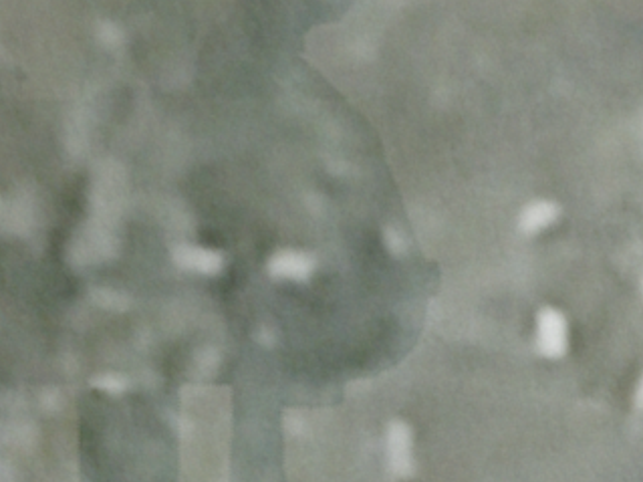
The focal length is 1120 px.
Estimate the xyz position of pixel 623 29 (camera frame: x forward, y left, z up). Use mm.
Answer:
(158, -40, 28)

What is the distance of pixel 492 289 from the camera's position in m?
0.167

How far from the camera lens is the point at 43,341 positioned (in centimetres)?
16.0

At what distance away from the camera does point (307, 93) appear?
15.5 centimetres

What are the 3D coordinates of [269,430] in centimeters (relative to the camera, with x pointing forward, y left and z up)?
(16.9, 0.8, -2.9)

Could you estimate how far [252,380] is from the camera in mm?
166

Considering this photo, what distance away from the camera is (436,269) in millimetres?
165

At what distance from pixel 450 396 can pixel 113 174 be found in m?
0.061

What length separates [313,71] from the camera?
0.154 meters

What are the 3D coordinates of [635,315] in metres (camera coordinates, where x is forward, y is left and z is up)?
(0.171, -0.046, -0.011)

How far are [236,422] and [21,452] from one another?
33 millimetres

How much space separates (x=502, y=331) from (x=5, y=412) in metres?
0.075

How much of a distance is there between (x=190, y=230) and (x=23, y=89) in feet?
0.100

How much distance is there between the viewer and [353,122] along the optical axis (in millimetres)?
157

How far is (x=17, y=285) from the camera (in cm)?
15.7

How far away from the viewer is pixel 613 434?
0.176 m
